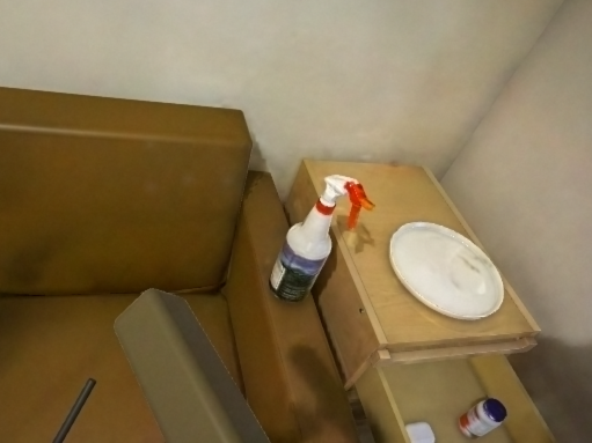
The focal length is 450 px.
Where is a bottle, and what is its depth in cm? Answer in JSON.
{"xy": [467, 422], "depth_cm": 93.5}
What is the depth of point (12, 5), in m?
0.815
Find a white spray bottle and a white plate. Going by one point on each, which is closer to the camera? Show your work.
White spray bottle: pixel (313, 249), depth ≈ 79.6 cm
White plate: pixel (440, 264), depth ≈ 101.7 cm
Depths: 79.6 < 101.7
Closer to the camera: white spray bottle
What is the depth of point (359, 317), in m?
0.905
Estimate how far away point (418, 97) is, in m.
1.155
